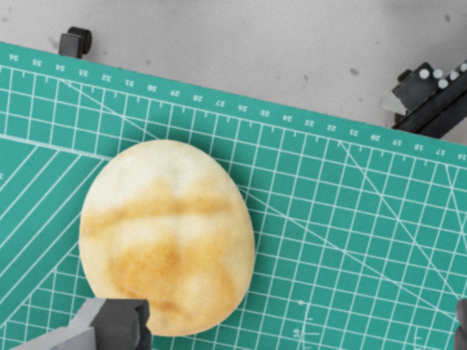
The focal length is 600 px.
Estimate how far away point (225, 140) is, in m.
0.265
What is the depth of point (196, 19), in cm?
100.0
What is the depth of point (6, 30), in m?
1.004
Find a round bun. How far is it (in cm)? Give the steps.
Position in the image: (157, 253)
Edge pixels: (91, 185), (247, 289)
Apparent size = √((247 − 91)² + (289 − 185)²) = 187 px
Physical size ≈ 7.7 cm
Distance = focal length × physical size / apparent size = 600 × 7.7 / 187 = 24.7 cm
